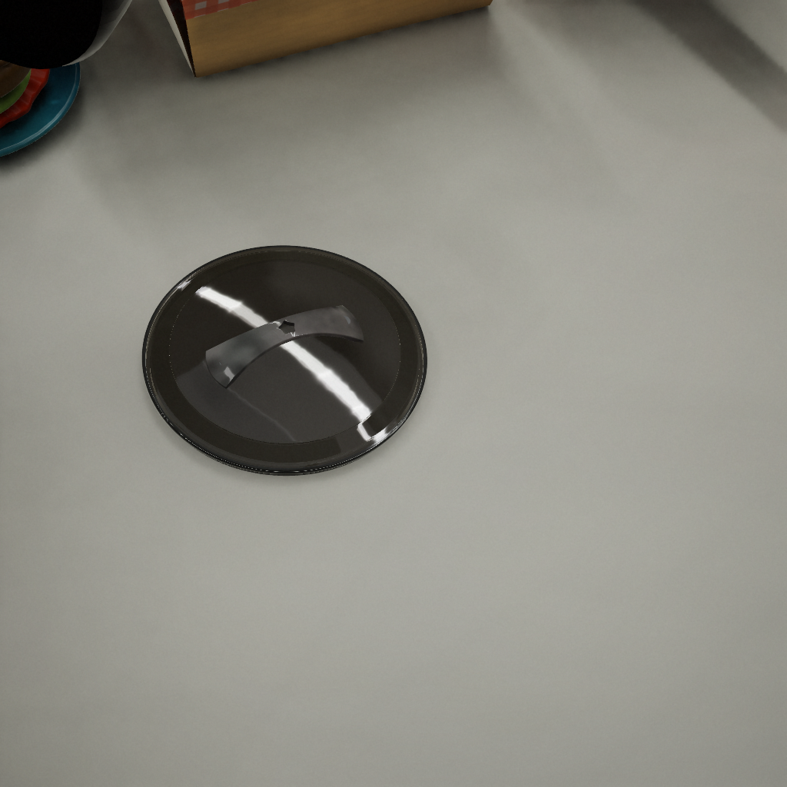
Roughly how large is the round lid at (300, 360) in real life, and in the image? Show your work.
Physical span ~ 11.1 cm
Opposite edges: (142, 360), (427, 360)
Apparent span = 427 - 142 = 285 px
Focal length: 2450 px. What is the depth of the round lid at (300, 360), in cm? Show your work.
Distance from the camera = focal length * physical span / apparent span = 2450 * 11.1 / 285 = 95.4 cm
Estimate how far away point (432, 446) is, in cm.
93.9
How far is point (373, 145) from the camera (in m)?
1.030
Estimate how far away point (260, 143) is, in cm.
102.7
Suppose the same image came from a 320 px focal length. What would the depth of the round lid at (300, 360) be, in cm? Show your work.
Distance from the camera = focal length * physical span / apparent span = 320 * 11.1 / 285 = 12.5 cm
